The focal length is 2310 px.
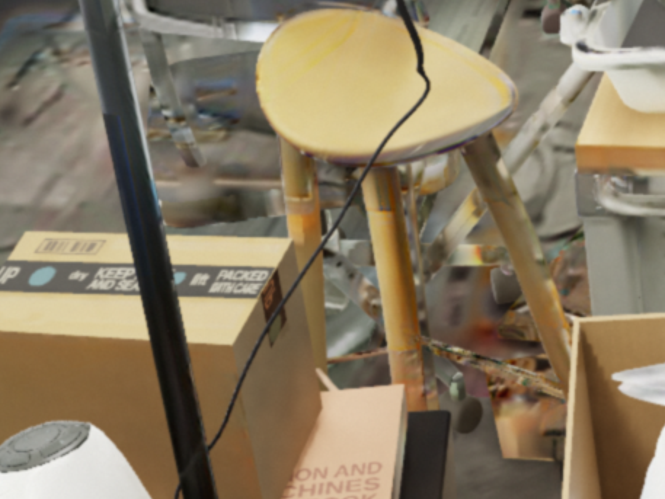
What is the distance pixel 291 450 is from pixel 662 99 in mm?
615

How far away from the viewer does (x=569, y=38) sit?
2458mm

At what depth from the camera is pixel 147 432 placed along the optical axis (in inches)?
104.00

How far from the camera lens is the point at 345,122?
3.016m

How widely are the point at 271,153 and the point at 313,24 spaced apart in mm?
402

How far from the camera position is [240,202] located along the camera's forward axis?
348.8cm

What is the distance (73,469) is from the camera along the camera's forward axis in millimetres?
1488

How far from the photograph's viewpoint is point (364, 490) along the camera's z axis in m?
2.720

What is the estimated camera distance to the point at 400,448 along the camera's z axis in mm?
2819

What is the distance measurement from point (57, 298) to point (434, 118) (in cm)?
57.4

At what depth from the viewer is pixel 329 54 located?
314.7cm

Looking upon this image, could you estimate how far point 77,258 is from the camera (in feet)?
9.013

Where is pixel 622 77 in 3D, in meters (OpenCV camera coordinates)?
(0.312, -0.185, 2.480)

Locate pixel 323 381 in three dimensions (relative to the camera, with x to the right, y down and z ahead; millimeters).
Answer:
(-12, 191, 3355)

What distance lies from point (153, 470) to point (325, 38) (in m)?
0.762

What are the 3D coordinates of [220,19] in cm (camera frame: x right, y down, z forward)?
(-16.3, -33.6, 338.9)
